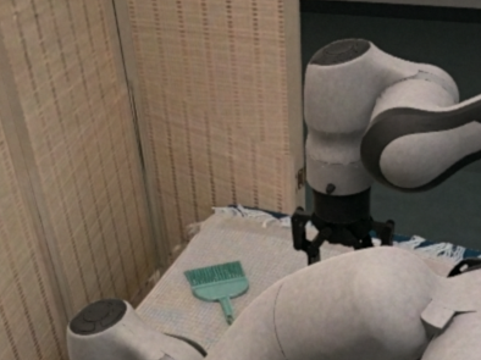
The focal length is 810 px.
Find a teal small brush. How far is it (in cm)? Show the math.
Position in the image: (237, 286)
Edges: (202, 300), (248, 281)
Size in pixels = √((248 − 202)² + (300 − 281)²) = 50 px
Actual size ≈ 10.5 cm
Distance from the camera = focal length × actual size ÷ size in pixels = 810 × 10.5 ÷ 50 = 170.1 cm
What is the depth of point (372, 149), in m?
0.88
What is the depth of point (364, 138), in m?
0.89
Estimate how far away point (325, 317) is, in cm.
62.4
